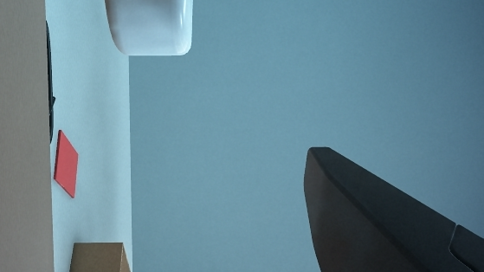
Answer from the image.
Query: How much approach distance remains between the fingertips and the spot at pixel (22,5), in meters?
Result: In the pointing direction, the distance still to close between the jaws and the spot at pixel (22,5) is 0.381 metres.
Query: Tell me the sideways distance I'd have to cover to line up with the spot at pixel (20,35). Measure in meters.
Result: The lateral move that lines the hand up with the spot at pixel (20,35) is 0.163 metres left.
Query: Identify whether the spot at pixel (22,5) is left or right of the gripper in the image.
Result: To center on the spot at pixel (22,5), the arm must translate left.
